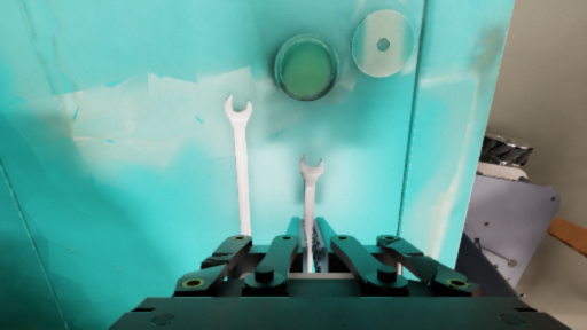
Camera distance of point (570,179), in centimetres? Roughly 116.0cm.
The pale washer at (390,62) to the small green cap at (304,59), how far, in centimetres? Roughly 5.5cm.
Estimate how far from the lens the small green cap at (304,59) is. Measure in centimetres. Roughly 17.7cm.
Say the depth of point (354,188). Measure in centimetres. Roughly 22.6cm.
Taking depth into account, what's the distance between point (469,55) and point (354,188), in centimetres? Roughly 11.0cm.
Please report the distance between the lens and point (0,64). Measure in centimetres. Roughly 19.5cm.
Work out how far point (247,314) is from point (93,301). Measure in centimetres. Roughly 27.3cm.
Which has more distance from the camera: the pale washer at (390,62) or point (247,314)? The pale washer at (390,62).
